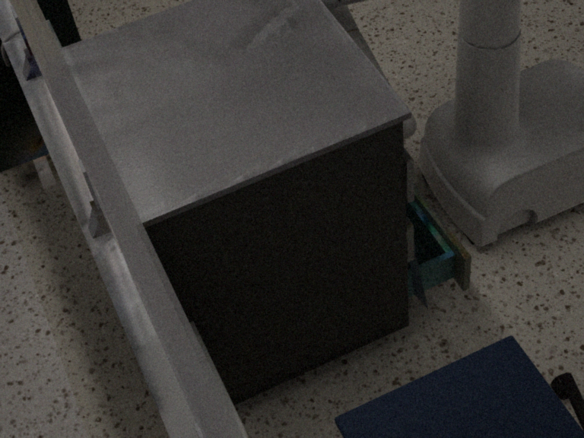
What's the distance from my viewpoint to point (289, 169) (feet)? Answer in JSON.
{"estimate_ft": 6.6}
Give me the range from the camera to point (490, 217). [feet] Answer in JSON.
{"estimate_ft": 9.0}
Calculate the distance from point (388, 416) to point (499, 26). [feet] Answer in JSON.
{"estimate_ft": 3.9}
Tell me the distance from the camera to point (388, 416). [feet] Answer in JSON.
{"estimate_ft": 5.0}
Point (348, 380) from point (490, 217), distance (feet)? Answer in JSON.
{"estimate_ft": 2.0}
i need the depth for point (499, 26)
[feet] Answer in JSON.
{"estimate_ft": 7.8}
